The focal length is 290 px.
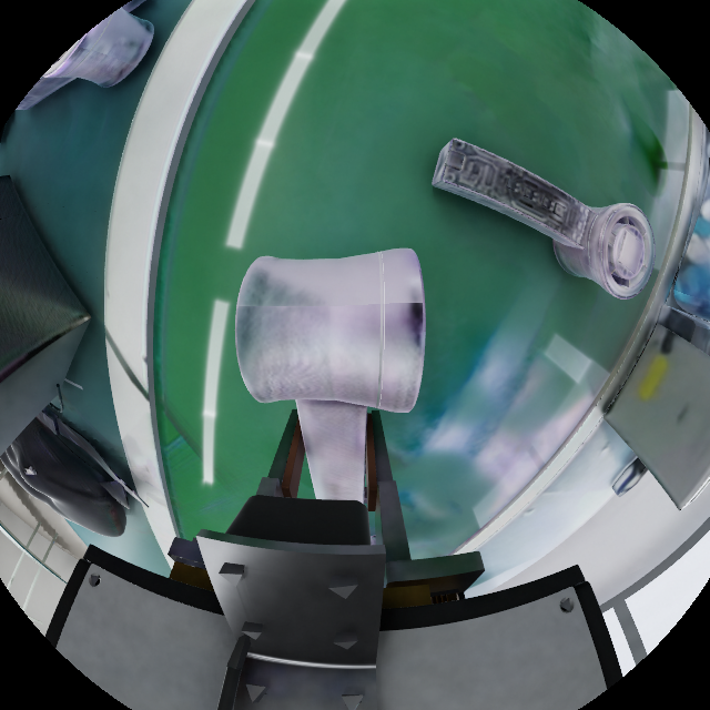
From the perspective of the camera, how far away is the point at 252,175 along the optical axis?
13.4 centimetres

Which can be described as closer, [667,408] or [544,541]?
[667,408]

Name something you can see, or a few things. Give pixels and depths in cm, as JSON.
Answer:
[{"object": "handheld fan", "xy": [325, 328], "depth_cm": 7.9}, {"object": "screw feeder", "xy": [656, 432], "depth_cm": 15.9}, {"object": "black bag", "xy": [74, 496], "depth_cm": 18.8}]

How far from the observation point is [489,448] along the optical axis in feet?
0.809

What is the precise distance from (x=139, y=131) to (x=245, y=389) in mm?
194

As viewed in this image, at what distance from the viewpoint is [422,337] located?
74 millimetres

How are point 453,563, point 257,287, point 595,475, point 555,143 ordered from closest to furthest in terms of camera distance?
point 453,563, point 257,287, point 555,143, point 595,475

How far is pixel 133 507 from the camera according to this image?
0.271m

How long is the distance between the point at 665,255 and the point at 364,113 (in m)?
0.315

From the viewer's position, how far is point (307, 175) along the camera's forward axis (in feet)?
0.451

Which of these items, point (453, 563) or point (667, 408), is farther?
point (667, 408)

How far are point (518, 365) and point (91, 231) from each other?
33.3cm

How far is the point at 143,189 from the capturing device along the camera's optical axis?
120mm

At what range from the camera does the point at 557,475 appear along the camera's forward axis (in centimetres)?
27.7

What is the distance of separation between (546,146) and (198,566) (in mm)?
268

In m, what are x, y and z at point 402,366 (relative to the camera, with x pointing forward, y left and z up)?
(0.077, -0.013, -0.003)

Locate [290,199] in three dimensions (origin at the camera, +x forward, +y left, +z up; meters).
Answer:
(0.143, 0.036, 0.087)

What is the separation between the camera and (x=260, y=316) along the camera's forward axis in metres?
0.078
